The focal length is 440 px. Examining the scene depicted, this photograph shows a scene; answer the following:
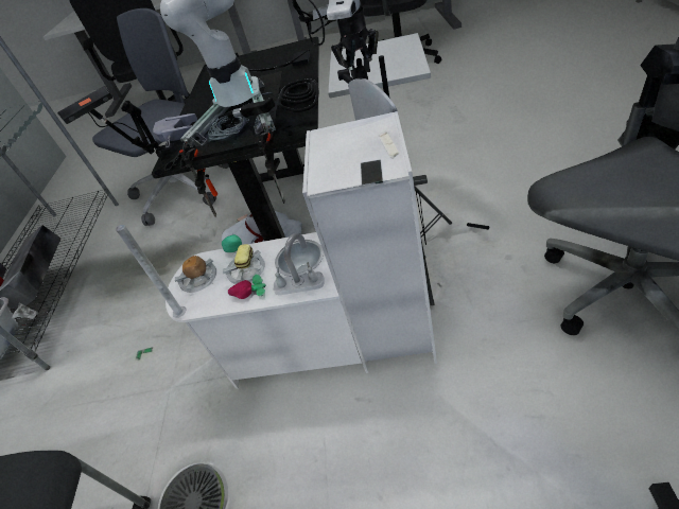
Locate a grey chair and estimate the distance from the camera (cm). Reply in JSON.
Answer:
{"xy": [638, 178], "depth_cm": 133.1}

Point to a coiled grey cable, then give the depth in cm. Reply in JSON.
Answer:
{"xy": [213, 133], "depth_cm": 162.1}

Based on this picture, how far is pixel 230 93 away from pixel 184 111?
355 millimetres

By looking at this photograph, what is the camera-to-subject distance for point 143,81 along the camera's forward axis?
257.1 cm

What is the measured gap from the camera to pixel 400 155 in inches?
41.62

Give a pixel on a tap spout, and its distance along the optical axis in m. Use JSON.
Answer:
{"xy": [292, 270], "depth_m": 1.305}

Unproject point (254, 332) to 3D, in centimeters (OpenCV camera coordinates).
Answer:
(-27.6, 25.2, 142.8)

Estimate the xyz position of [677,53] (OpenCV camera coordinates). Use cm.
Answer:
(98.2, -58.4, 128.5)

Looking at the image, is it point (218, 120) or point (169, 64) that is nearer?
point (218, 120)

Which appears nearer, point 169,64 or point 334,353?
point 334,353

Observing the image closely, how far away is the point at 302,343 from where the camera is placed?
1474 mm

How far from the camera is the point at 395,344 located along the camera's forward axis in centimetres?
149.8

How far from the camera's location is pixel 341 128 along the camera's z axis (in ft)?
3.973

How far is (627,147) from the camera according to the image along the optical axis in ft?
4.754

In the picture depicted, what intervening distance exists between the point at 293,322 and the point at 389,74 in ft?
3.631

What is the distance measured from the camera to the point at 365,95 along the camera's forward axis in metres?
1.316

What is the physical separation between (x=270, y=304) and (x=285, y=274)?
0.401 feet

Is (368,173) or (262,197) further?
(262,197)

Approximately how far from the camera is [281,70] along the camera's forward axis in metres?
1.956

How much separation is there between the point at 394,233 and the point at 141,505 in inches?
45.59
